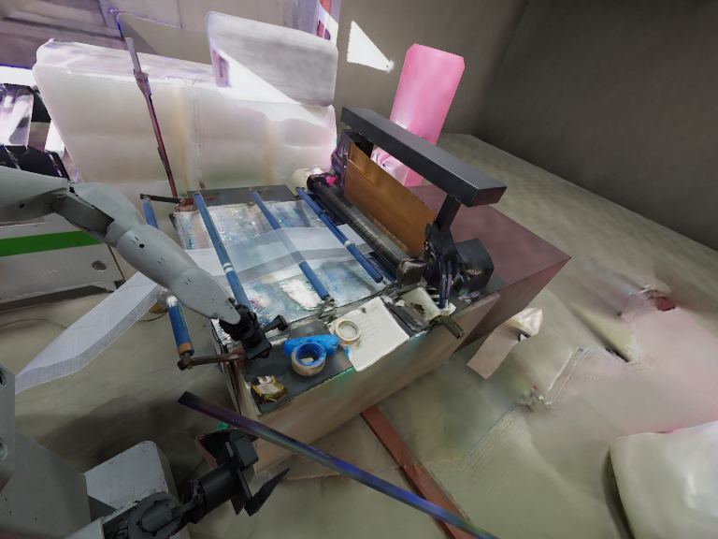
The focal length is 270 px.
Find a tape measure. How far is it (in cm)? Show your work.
Location: (259, 387)
Edges: (250, 391), (285, 386)
Size in pixels = sqrt((285 - 250)^2 + (391 - 386)^2) = 35 px
True size: about 9.9 cm
Depth = focal length * true size / size in pixels = 270 * 9.9 / 35 = 76.4 cm
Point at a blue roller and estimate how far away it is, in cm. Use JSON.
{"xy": [222, 254], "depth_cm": 104.2}
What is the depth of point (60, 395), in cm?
131.9
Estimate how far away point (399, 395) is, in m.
1.690
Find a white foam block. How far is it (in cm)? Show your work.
Location: (272, 75)
Edges: (210, 53), (337, 67)
Size in pixels = sqrt((337 - 210)^2 + (67 - 53)^2) = 128 px
True size: about 66.8 cm
Depth = focal length * true size / size in pixels = 270 * 66.8 / 128 = 140.9 cm
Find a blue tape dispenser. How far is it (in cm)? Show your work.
Location: (308, 344)
Edges: (309, 337), (314, 374)
Size in pixels = sqrt((314 - 309)^2 + (374 - 337)^2) = 37 px
True size: about 11.7 cm
Depth = focal length * true size / size in pixels = 270 * 11.7 / 37 = 85.4 cm
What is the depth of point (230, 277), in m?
0.967
